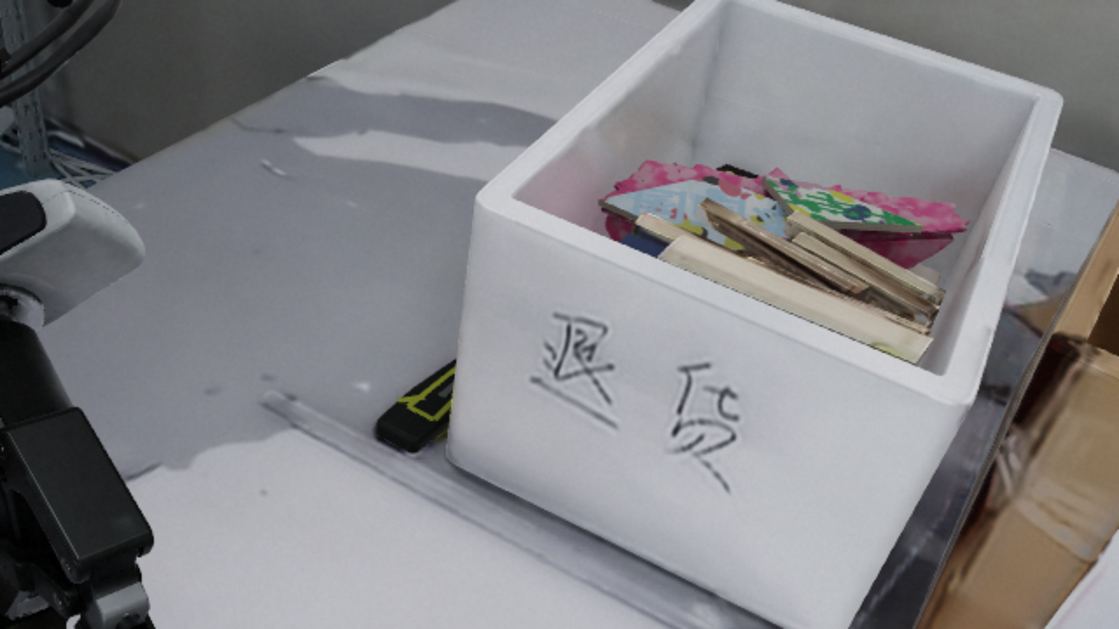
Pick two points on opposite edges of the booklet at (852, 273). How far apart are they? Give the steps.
Actual span ≈ 9.3 cm
Endpoints: (792, 241), (935, 319)
Apparent span = √((935 - 792)² + (319 - 241)²) = 163 px
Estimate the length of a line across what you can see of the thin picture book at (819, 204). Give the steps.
Actual span ≈ 10.3 cm
Endpoints: (764, 188), (913, 232)
Apparent span = √((913 - 764)² + (232 - 188)²) = 155 px
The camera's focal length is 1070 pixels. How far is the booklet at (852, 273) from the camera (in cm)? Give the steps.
Distance from the camera = focal length × actual span / apparent span = 1070 × 9.3 / 163 = 61.0 cm
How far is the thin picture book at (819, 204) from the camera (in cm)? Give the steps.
Distance from the camera = focal length × actual span / apparent span = 1070 × 10.3 / 155 = 71.1 cm
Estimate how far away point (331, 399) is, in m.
0.739
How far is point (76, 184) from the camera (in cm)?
210.7
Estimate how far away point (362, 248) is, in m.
0.874
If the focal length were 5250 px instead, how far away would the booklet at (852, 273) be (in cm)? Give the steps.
Distance from the camera = focal length × actual span / apparent span = 5250 × 9.3 / 163 = 299.5 cm
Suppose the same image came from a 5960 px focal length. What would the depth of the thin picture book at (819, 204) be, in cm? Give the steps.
Distance from the camera = focal length × actual span / apparent span = 5960 × 10.3 / 155 = 396.1 cm
